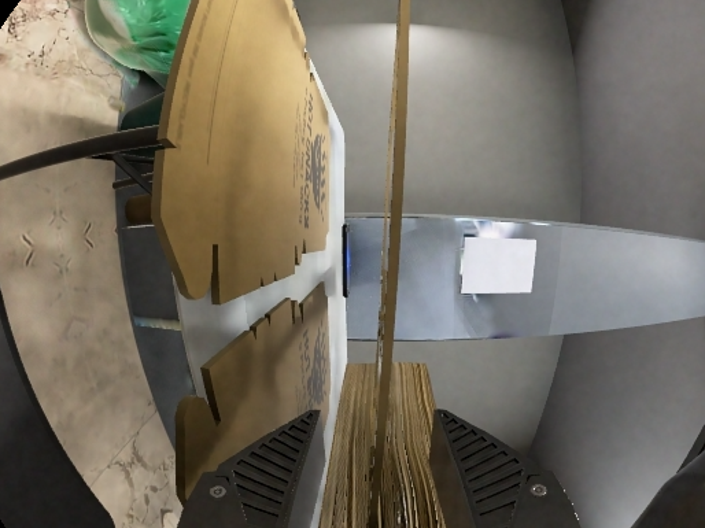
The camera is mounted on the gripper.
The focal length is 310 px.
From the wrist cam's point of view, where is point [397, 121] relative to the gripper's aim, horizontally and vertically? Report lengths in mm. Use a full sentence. In the plane normal to the approach direction, the tool must move to align with point [397, 121] by 8mm right and 126mm up.
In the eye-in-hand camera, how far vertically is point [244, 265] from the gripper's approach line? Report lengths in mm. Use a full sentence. To line the gripper up with point [244, 265] in its own frame, it must move 62mm up.
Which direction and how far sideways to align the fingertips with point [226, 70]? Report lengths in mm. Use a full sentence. To line the gripper up with point [226, 70], it needs to move 70mm left.
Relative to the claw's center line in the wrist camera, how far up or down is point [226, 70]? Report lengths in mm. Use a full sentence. According to the wrist camera, point [226, 70] sits relative to the claw's center line at 158mm up.
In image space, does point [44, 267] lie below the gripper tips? No.
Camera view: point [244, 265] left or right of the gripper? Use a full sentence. Horizontally, point [244, 265] is offset from the gripper to the left.
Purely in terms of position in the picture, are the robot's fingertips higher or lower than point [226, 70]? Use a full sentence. The robot's fingertips are lower in the picture.
